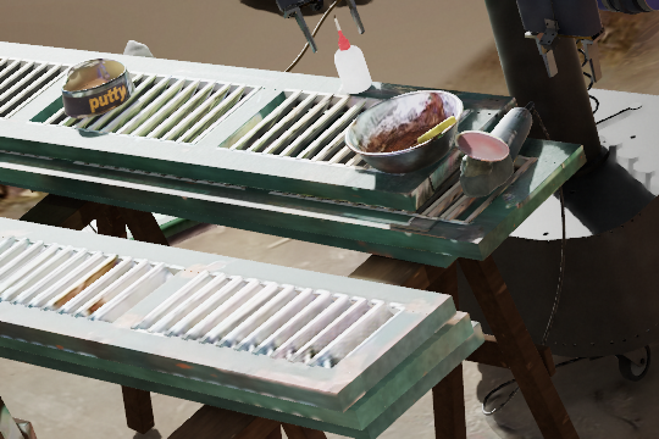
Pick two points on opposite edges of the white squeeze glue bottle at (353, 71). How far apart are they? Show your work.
Physical span ≈ 8.7 cm
Endpoints: (346, 50), (360, 92)
Span in pixels = √((360 − 346)² + (92 − 50)²) = 44 px
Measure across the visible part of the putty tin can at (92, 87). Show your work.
Physical span ≈ 14.0 cm
Endpoints: (62, 97), (129, 75)
Span in pixels = √((129 − 62)² + (97 − 75)²) = 71 px
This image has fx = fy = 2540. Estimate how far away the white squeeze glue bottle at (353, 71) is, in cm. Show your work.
Depth = focal length × physical span ÷ span in pixels = 2540 × 8.7 ÷ 44 = 502.2 cm
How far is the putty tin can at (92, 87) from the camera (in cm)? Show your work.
Depth = focal length × physical span ÷ span in pixels = 2540 × 14.0 ÷ 71 = 500.8 cm
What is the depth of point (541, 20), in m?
4.42
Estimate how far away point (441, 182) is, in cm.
448.4
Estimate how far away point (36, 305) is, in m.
4.46
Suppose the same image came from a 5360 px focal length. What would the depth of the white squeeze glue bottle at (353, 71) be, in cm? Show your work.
Depth = focal length × physical span ÷ span in pixels = 5360 × 8.7 ÷ 44 = 1059.8 cm
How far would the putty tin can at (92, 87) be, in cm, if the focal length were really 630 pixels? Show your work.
Depth = focal length × physical span ÷ span in pixels = 630 × 14.0 ÷ 71 = 124.2 cm
